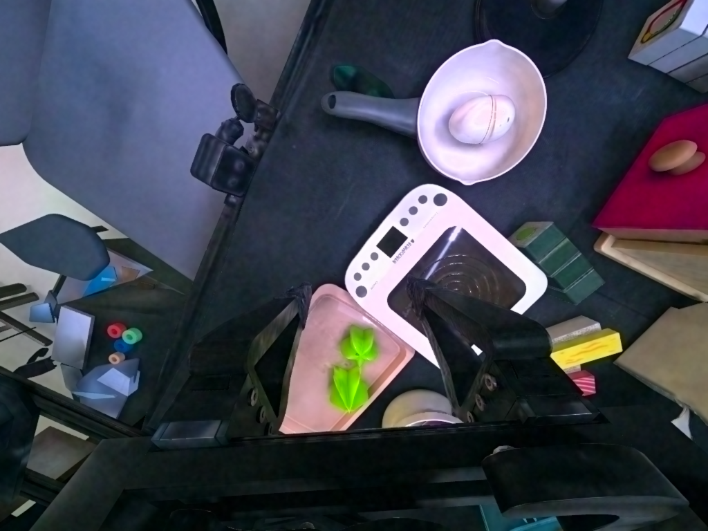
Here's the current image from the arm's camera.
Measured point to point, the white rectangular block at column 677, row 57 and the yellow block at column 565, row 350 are 30.0 cm apart.
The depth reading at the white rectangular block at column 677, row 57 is 19.9 cm.
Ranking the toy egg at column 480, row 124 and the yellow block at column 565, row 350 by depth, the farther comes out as the yellow block.
